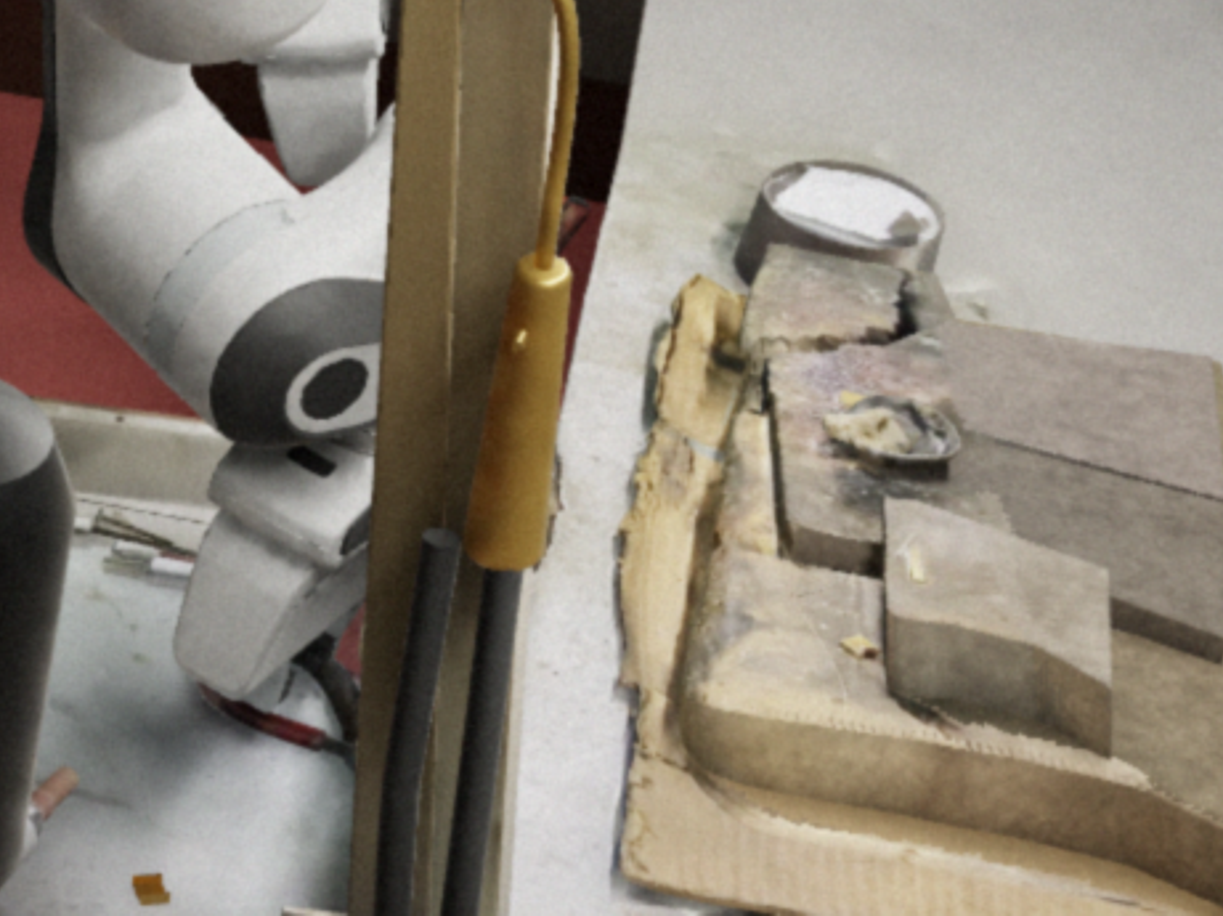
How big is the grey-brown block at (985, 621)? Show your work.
Physical size ~ 9.0 cm
Edge pixels: (883, 588), (1111, 662)
Apparent size = sqrt((1111 - 883)**2 + (662 - 588)**2) = 240 px
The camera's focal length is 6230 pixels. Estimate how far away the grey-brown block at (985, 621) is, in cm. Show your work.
Distance from the camera = focal length * physical size / apparent size = 6230 * 9.0 / 240 = 233.6 cm
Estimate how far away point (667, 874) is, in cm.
229.1
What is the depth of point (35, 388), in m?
4.535
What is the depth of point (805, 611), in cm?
241.3
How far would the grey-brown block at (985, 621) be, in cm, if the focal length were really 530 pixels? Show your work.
Distance from the camera = focal length * physical size / apparent size = 530 * 9.0 / 240 = 19.9 cm
